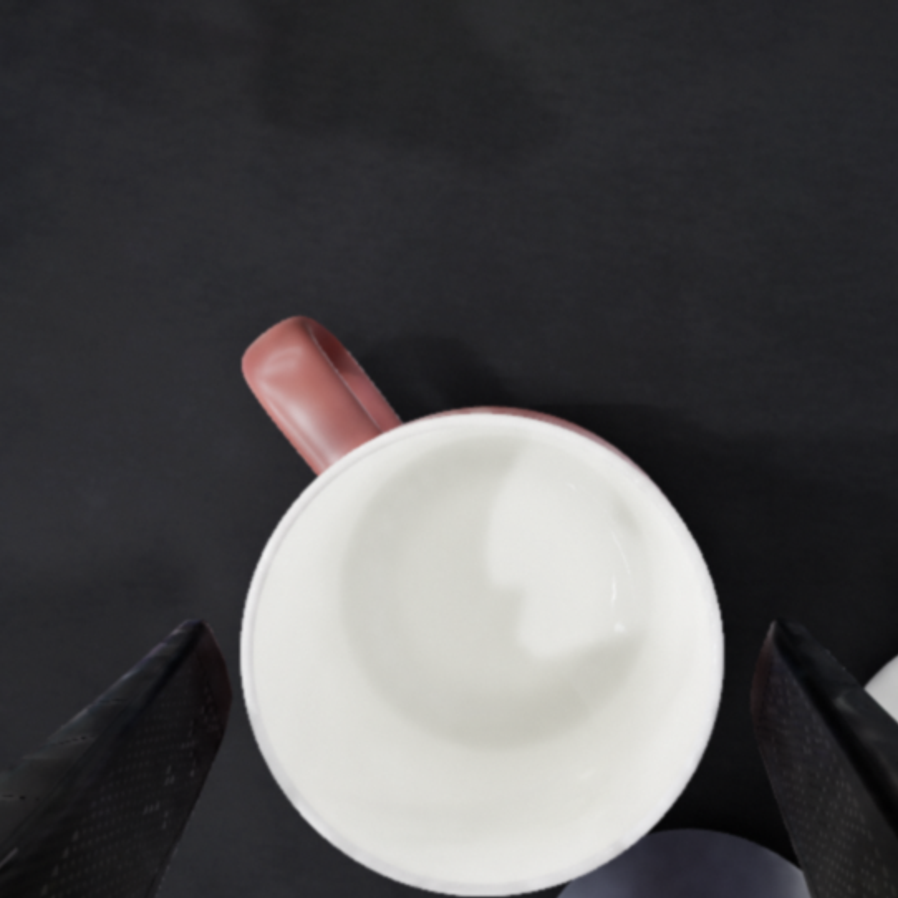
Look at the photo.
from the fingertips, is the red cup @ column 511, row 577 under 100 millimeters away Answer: yes
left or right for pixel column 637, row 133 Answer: right
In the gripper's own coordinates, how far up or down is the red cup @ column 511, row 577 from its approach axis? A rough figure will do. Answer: down: 3 centimeters
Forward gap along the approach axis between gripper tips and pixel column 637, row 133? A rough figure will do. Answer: about 13 centimeters
